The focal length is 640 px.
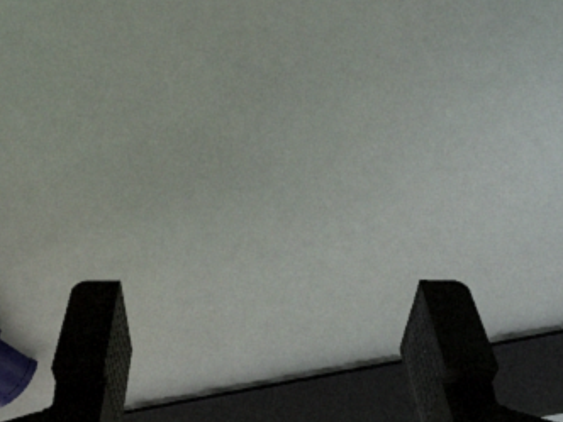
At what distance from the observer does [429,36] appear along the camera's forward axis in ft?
0.532

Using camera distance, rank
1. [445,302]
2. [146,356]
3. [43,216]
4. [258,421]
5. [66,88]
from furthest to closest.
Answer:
[258,421]
[146,356]
[43,216]
[66,88]
[445,302]

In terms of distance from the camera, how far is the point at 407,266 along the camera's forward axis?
0.210 metres

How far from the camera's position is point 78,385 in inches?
3.49

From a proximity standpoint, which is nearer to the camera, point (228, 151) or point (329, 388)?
point (228, 151)

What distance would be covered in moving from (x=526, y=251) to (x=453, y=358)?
131mm

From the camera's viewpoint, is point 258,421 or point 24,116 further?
point 258,421

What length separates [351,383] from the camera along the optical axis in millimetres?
238

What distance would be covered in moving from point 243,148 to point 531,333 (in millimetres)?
135

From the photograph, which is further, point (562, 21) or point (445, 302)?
point (562, 21)

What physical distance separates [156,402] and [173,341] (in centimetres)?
3.6

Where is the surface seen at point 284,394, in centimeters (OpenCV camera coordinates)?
(0.1, 7.0, 23.8)

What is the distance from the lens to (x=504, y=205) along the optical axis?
0.652 feet

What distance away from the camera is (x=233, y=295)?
0.208 metres

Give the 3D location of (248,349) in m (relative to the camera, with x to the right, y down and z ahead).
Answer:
(-0.012, 0.050, 0.226)

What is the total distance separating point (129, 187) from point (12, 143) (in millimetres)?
33

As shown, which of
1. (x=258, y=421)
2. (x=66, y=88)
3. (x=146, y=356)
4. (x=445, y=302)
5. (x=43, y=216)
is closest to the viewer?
(x=445, y=302)

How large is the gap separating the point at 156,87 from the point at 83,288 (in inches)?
2.96

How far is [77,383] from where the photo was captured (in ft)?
0.291

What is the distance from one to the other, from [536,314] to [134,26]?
0.169 m

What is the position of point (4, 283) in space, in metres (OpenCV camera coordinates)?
(-0.087, 0.023, 0.193)

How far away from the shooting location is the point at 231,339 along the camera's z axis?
0.221 meters

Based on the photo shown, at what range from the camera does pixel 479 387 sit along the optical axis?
0.305ft
